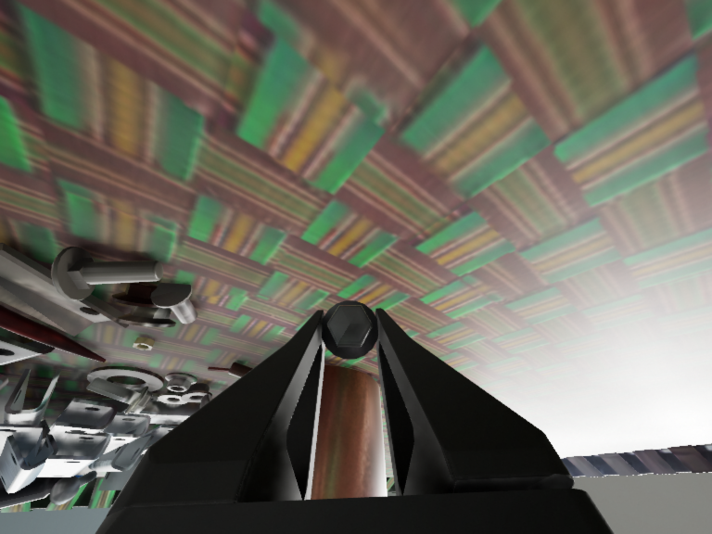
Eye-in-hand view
sensor-to-dark grey metal hardware located at (342, 331) distance = 95mm
sensor-to-bracket located at (10, 455) distance = 195mm
sensor-to-dark red screwdriver located at (30, 327) distance = 148mm
sensor-to-grey bolt located at (184, 313) distance = 145mm
sensor-to-point at (26, 309) distance = 133mm
